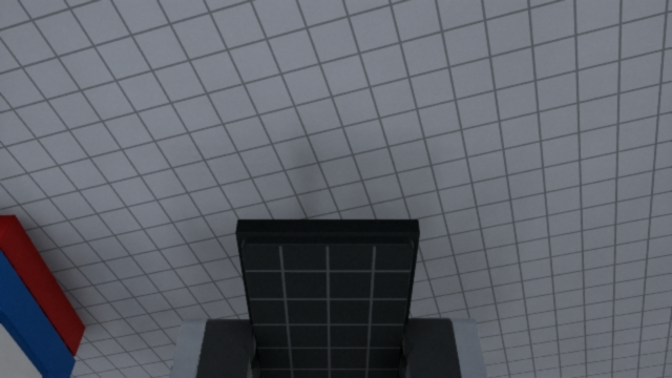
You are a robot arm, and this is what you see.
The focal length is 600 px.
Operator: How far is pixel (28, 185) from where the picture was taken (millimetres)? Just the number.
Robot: 139
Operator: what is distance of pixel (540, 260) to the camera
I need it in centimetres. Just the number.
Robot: 15.8
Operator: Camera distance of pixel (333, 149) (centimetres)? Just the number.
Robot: 13.2
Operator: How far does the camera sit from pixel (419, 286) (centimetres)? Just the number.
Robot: 16.5
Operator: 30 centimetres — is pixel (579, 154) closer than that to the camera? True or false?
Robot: true
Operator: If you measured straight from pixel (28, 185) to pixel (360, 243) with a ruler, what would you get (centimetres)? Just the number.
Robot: 8.4
